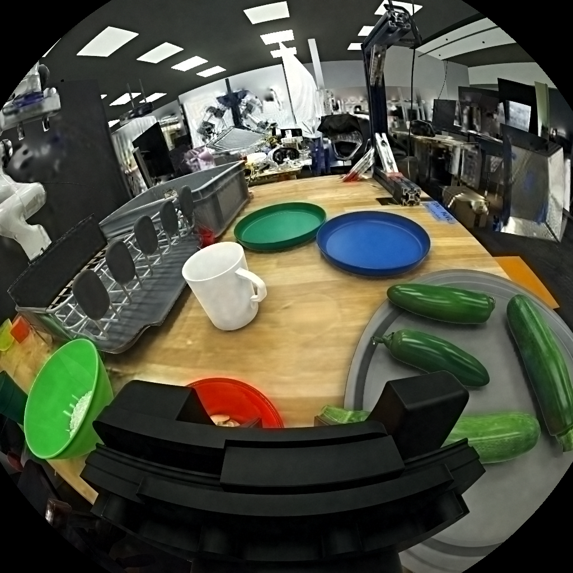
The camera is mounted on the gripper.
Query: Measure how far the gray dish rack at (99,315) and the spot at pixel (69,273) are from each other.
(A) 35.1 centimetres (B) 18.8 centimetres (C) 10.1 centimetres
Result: A
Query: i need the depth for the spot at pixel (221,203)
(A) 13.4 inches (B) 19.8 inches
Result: B
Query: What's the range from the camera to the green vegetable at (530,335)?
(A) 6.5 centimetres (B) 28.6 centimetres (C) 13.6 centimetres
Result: C
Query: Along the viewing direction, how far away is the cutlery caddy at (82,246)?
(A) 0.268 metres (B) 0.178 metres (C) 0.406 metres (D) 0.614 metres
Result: C
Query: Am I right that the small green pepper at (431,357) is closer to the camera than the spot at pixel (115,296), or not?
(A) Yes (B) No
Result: A
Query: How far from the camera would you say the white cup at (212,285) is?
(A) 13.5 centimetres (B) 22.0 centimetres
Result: B
